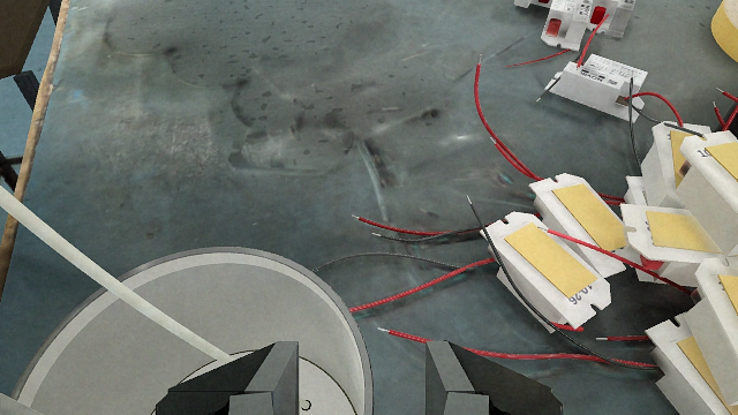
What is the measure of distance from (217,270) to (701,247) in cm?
28.9

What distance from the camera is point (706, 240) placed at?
31.0 centimetres

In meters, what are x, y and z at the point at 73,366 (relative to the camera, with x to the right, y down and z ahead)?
(-0.098, 0.052, 0.164)

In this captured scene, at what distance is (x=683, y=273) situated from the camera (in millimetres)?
312

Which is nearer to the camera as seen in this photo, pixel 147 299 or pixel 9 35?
pixel 147 299

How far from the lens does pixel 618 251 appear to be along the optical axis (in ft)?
1.11

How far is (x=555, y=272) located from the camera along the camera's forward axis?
32.8 cm

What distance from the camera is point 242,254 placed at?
0.17 metres

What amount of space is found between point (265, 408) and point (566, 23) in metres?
0.56

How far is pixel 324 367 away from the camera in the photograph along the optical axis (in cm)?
22.7

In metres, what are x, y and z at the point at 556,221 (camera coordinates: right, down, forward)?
(0.136, 0.010, 0.360)

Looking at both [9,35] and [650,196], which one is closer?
[650,196]

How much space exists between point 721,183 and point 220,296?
29.8 centimetres

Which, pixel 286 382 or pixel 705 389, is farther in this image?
pixel 705 389

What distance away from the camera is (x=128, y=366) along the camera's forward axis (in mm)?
191

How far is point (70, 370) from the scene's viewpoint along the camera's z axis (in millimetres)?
163

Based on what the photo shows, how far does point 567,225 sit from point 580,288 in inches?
2.07
